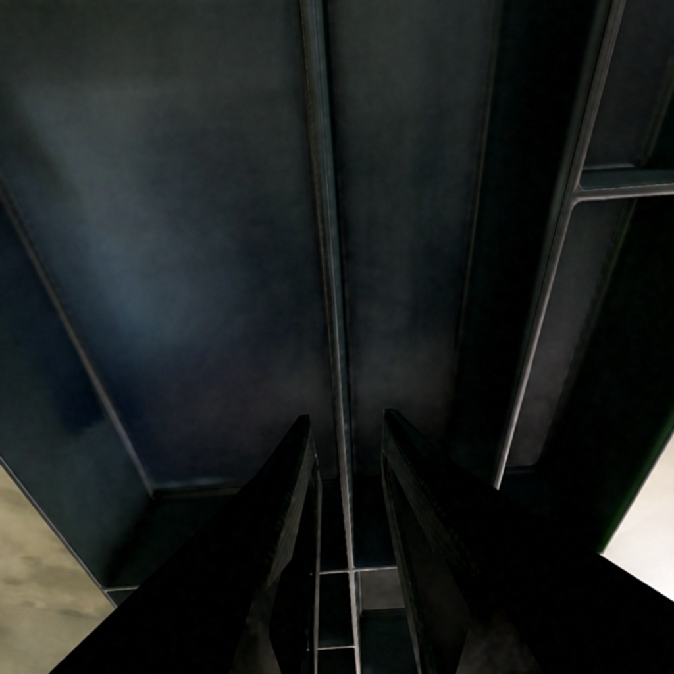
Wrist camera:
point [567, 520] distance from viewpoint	12.2 cm
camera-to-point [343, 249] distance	9.5 cm
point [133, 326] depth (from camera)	10.5 cm
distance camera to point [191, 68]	7.5 cm
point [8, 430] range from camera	8.4 cm
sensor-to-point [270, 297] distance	10.2 cm
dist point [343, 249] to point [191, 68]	5.6 cm
